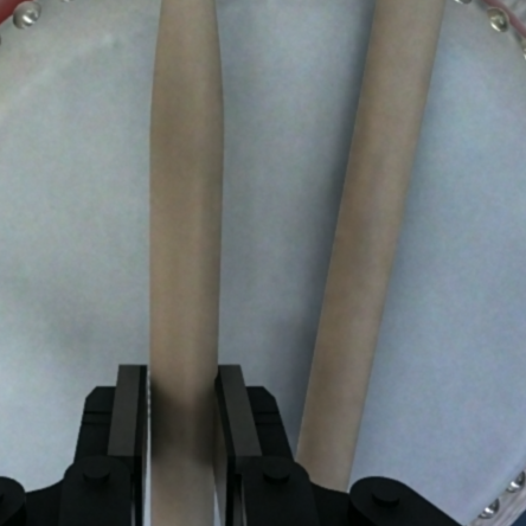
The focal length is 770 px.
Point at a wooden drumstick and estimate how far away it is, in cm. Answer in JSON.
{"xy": [184, 409], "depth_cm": 16.8}
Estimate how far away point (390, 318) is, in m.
0.21
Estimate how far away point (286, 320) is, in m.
0.21
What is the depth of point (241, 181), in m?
0.20
